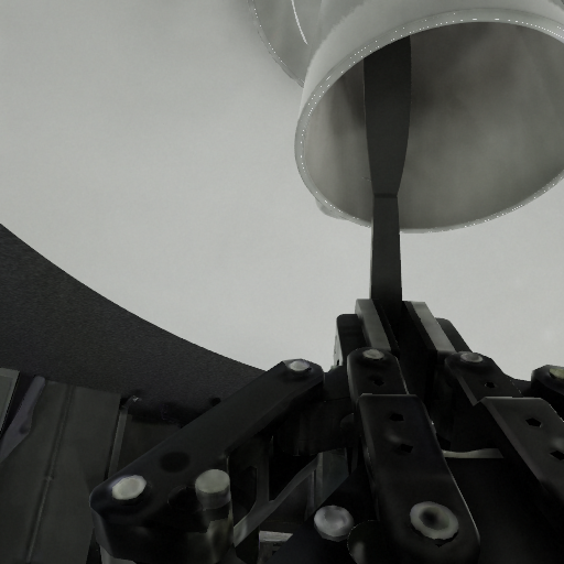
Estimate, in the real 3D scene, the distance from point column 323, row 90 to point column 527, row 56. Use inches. It comes to 3.5 inches.
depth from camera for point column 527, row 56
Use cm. 17.9 centimeters.
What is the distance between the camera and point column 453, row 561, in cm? It's 6.3 centimeters away.
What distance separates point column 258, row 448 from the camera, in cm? I'd estimate 10.0 centimeters.
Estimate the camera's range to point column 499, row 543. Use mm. Estimated at 76 millimeters.
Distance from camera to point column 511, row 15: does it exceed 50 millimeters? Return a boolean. True
